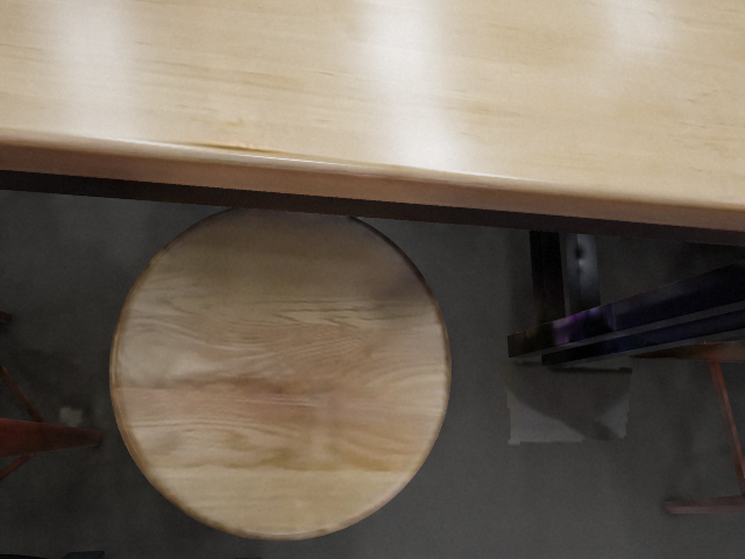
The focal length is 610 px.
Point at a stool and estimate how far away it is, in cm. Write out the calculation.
Pixel: (320, 361)
Edge pixels: (109, 363), (450, 389)
Span in pixels = sqrt((450 - 109)^2 + (389 - 363)^2) = 342 px
Physical span ≈ 32.9 cm
Depth = focal length * physical span / span in pixels = 610 * 32.9 / 342 = 58.7 cm
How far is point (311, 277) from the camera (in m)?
0.62
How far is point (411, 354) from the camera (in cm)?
62.6
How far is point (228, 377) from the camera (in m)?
0.58
